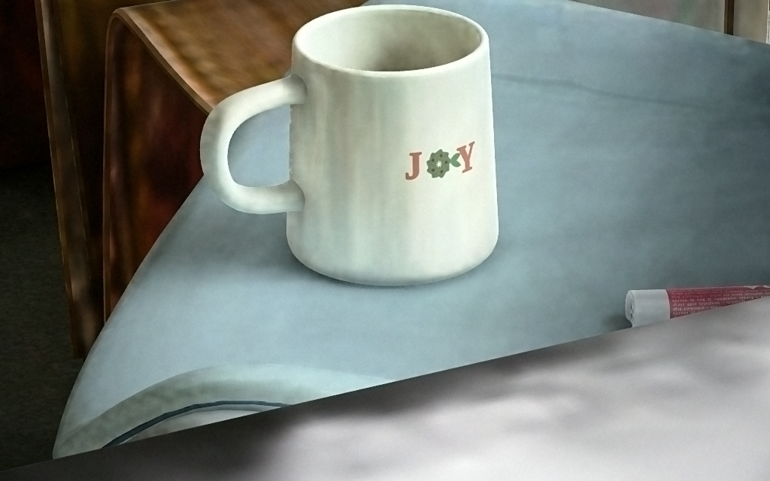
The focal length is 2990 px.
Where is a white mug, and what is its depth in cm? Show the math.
Location: (389, 89)
Edges: (200, 154), (493, 140)
Apparent size = √((493 - 200)² + (154 - 140)²) = 293 px
Physical size ≈ 13.3 cm
Depth = focal length × physical size / apparent size = 2990 × 13.3 / 293 = 135.7 cm
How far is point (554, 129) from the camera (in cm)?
148.7
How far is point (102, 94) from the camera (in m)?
2.44
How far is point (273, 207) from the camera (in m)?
1.34
